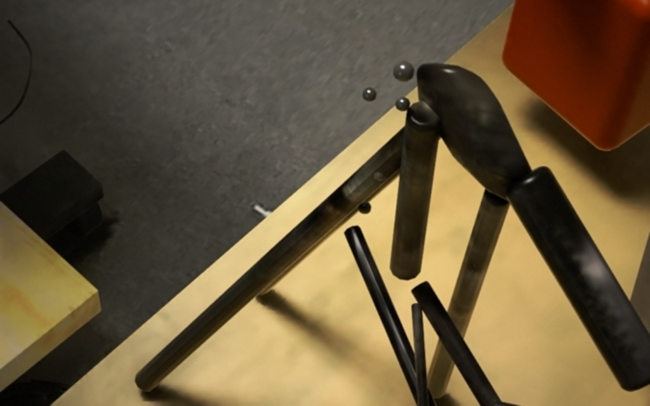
<question>Quick check: how far is the black tripod at (617,333) from the spot at (369,360) in centimeters? Number only.</question>
<answer>22.9</answer>
<question>Less than 80 cm from the camera: is that where the black tripod at (617,333) is?</question>
<answer>yep</answer>
<question>Let me know the depth of the spot at (68,300). Answer in centimeters. Number only.</question>
<answer>172.1</answer>
<question>Taking 100 cm as the threshold, is the spot at (369,360) beyond it from the camera?</question>
<answer>nope</answer>
<question>nearer the camera? the spot at (648,270) or the spot at (265,234)</question>
<answer>spot at (648,270)</answer>
<question>How far back from the lens is the spot at (94,392) in centimeters? Number only.</question>
<answer>79.1</answer>
<question>Tell me the distance between the camera and the spot at (237,253). Answer in centimeters. Number only.</question>
<answer>83.3</answer>
<question>Tell me the distance from the viewpoint to the spot at (552,306). Answer in centimeters. Number only.</question>
<answer>82.0</answer>
